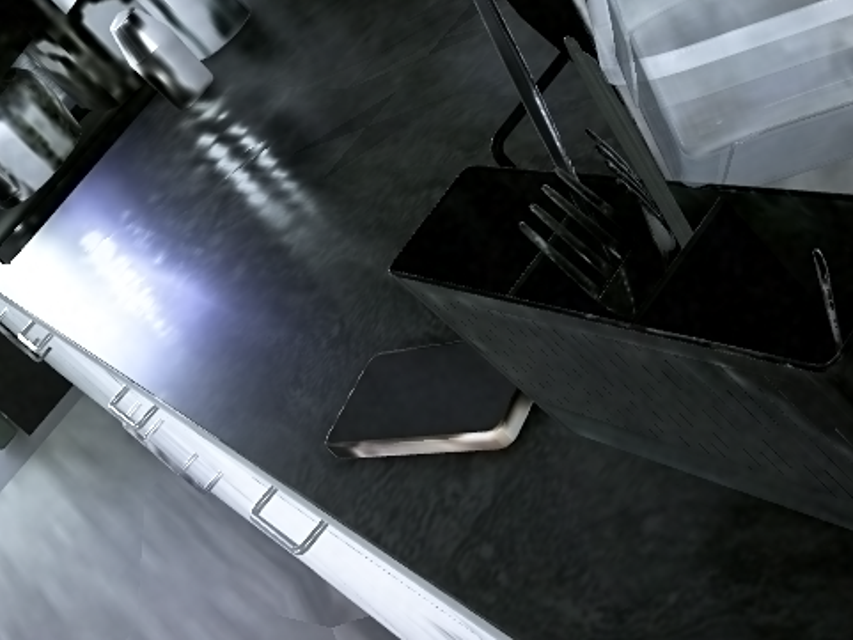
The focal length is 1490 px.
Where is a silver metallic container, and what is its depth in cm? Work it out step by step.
Position in the image: (181, 70)
Edge pixels: (118, 14), (201, 97)
Span in pixels = sqrt((201 - 118)**2 + (97 - 14)**2) = 117 px
True span ~ 12.6 cm
Depth = focal length * true span / span in pixels = 1490 * 12.6 / 117 = 160.5 cm
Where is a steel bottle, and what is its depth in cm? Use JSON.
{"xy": [210, 18], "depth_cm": 168.9}
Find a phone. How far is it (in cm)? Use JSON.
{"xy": [438, 392], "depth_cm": 82.1}
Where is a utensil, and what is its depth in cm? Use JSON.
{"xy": [635, 137], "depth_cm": 44.6}
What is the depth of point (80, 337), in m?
1.345
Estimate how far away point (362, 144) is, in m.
1.194
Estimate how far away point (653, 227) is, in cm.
48.9
